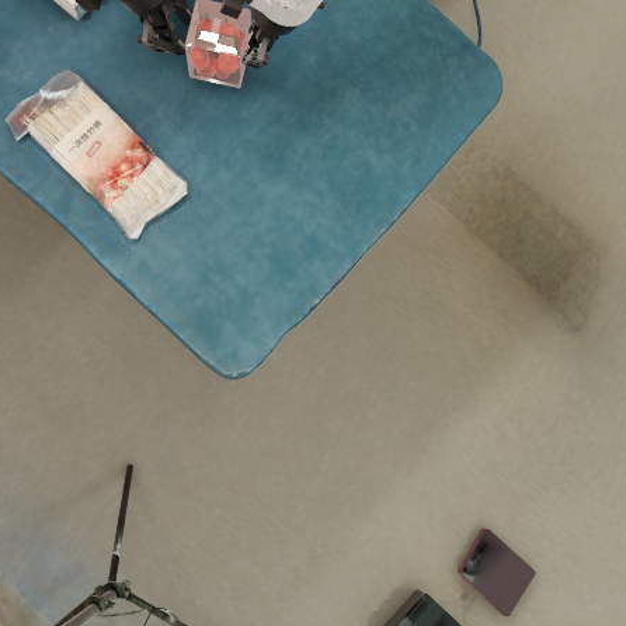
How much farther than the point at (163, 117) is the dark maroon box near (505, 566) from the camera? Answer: About 61 centimeters.
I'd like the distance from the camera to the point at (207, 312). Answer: About 147 centimeters.
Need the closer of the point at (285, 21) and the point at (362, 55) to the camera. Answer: The point at (285, 21).
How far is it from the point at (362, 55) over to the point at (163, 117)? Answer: About 35 centimeters.
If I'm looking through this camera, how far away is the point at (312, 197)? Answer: About 152 centimeters.
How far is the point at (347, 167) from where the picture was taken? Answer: About 154 centimeters.
